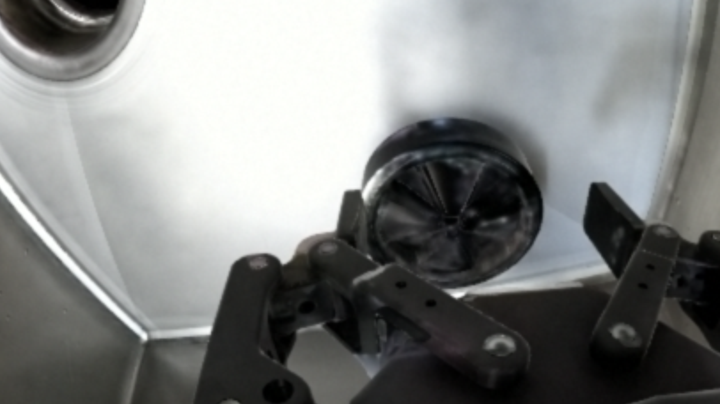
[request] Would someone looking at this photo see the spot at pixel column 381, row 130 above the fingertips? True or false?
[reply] true
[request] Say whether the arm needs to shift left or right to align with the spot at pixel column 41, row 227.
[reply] left
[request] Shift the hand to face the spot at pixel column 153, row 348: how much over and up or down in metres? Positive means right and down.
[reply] [-0.23, 0.16]
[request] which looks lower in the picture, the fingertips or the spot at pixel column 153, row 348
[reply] the spot at pixel column 153, row 348
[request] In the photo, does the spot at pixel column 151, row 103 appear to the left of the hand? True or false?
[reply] true
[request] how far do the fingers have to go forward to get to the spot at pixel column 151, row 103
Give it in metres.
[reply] 0.03
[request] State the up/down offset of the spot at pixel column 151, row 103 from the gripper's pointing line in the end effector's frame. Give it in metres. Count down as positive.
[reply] -0.04
